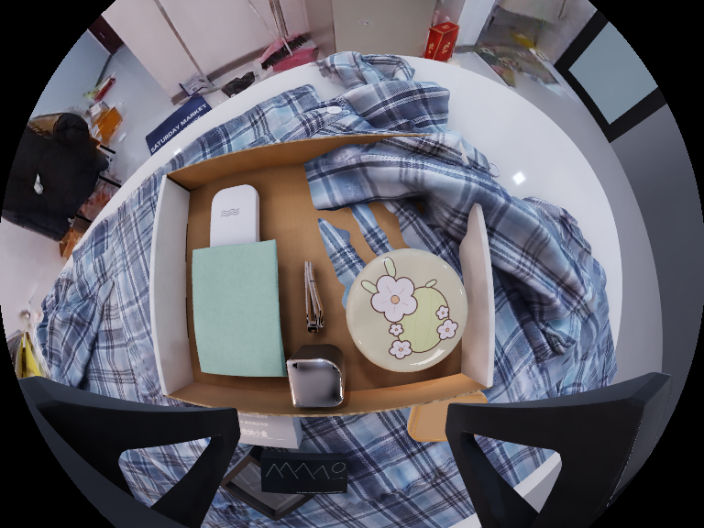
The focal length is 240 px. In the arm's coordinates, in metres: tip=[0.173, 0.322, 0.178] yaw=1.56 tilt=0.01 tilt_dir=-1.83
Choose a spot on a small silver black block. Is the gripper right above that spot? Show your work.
Small silver black block: pixel (306, 379)
Going straight down, the gripper lands at: (347, 363)
Gap right in the picture ≈ -0.022 m
Gap up in the picture ≈ 0.002 m
Picture right, in the arm's axes = (cos(yaw), sin(yaw)) = (cos(1.56), sin(1.56)) = (0.011, 1.000)
Picture up, in the arm's axes = (-sin(yaw), cos(yaw)) = (-1.000, 0.011)
Move = gap right × picture right + gap up × picture up = -0.022 × (0.011, 1.000) + 0.002 × (-1.000, 0.011) = (-0.002, -0.022) m
Goal = tip + move = (0.173, 0.322) + (-0.002, -0.022) = (0.171, 0.300) m
Distance to move = √((-0.002)² + (-0.022)²) = 0.022 m
Lined up (within 0.02 m)? 0.022 ≥ 0.02, so no
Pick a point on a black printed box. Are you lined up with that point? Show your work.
Black printed box: pixel (278, 468)
Going straight down, the gripper lands at: (347, 363)
Gap right in the picture ≈ -0.053 m
Gap up in the picture ≈ -0.087 m
Picture right, in the arm's axes = (cos(yaw), sin(yaw)) = (cos(1.56), sin(1.56)) = (0.011, 1.000)
Picture up, in the arm's axes = (-sin(yaw), cos(yaw)) = (-1.000, 0.011)
Move = gap right × picture right + gap up × picture up = -0.053 × (0.011, 1.000) + (-0.087) × (-1.000, 0.011) = (0.086, -0.054) m
Goal = tip + move = (0.173, 0.322) + (0.086, -0.054) = (0.259, 0.268) m
Distance to move = √(0.086² + (-0.054)²) = 0.102 m
Lined up (within 0.02 m)? 0.102 ≥ 0.02, so no
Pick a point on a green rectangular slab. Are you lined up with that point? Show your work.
Green rectangular slab: pixel (230, 294)
Going straight down, the gripper lands at: (347, 363)
Gap right in the picture ≈ -0.083 m
Gap up in the picture ≈ 0.051 m
Picture right, in the arm's axes = (cos(yaw), sin(yaw)) = (cos(1.56), sin(1.56)) = (0.011, 1.000)
Picture up, in the arm's axes = (-sin(yaw), cos(yaw)) = (-1.000, 0.011)
Move = gap right × picture right + gap up × picture up = -0.083 × (0.011, 1.000) + 0.051 × (-1.000, 0.011) = (-0.052, -0.082) m
Goal = tip + move = (0.173, 0.322) + (-0.052, -0.082) = (0.121, 0.240) m
Distance to move = √((-0.052)² + (-0.082)²) = 0.097 m
Lined up (within 0.02 m)? 0.097 ≥ 0.02, so no
